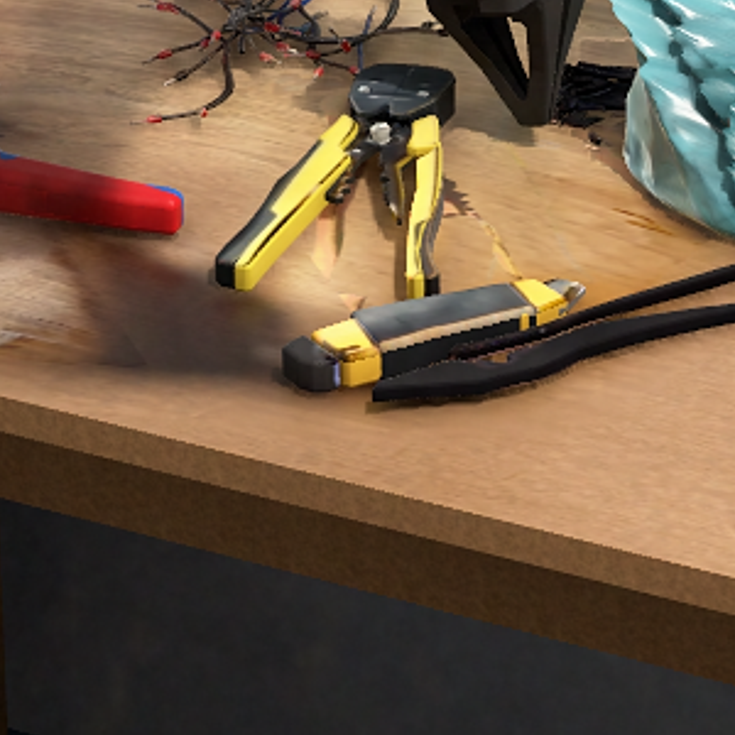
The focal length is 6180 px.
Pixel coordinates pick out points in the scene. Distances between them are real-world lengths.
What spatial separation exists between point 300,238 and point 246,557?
0.558 ft

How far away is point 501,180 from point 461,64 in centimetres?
13.2

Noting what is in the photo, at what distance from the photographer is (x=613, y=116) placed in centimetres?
297.0

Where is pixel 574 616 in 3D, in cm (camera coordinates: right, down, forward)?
(9.0, 10.8, 269.1)

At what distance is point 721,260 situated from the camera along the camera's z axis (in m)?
2.829

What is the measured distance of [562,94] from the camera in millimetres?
2983

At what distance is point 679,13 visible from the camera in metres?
2.876

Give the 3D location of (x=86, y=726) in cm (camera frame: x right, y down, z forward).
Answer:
(-17.7, 22.7, 390.4)

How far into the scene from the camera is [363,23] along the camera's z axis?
3071 mm

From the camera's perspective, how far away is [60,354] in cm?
275.3

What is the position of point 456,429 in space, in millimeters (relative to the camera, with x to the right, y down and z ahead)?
(39, 27, 2684)

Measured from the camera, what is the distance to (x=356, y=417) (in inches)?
106.12

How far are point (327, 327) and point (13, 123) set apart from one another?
267mm

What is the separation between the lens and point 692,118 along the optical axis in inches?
112.73

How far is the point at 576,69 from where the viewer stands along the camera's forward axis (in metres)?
2.994
